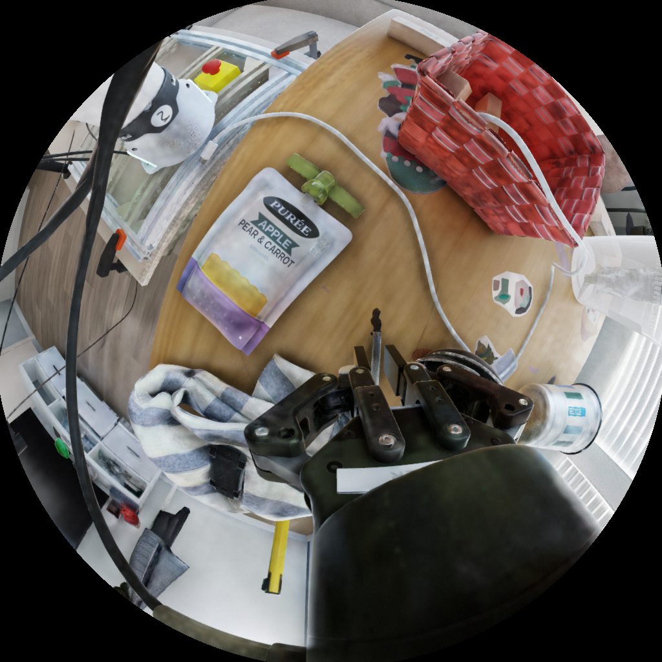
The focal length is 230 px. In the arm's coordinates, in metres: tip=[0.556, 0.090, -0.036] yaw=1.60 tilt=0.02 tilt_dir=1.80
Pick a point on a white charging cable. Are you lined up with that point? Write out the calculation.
White charging cable: pixel (207, 154)
Going straight down, the gripper lands at: (370, 351)
Offset right in the picture ≈ -0.121 m
Offset up in the picture ≈ 0.170 m
Picture right, in the arm's axes = (cos(yaw), sin(yaw)) = (cos(1.60), sin(1.60)) = (-0.029, 1.000)
Picture up, in the arm's axes = (-sin(yaw), cos(yaw)) = (-1.000, -0.029)
Move = offset right * picture right + offset up * picture up = -0.121 * (-0.029, 1.000) + 0.170 * (-1.000, -0.029) = (-0.166, -0.126) m
Goal = tip + move = (0.556, 0.090) + (-0.166, -0.126) = (0.390, -0.036) m
Length of the move = sqrt((-0.166)^2 + (-0.126)^2) = 0.208 m
Lined up (within 0.02 m)? 0.208 >= 0.02, so no
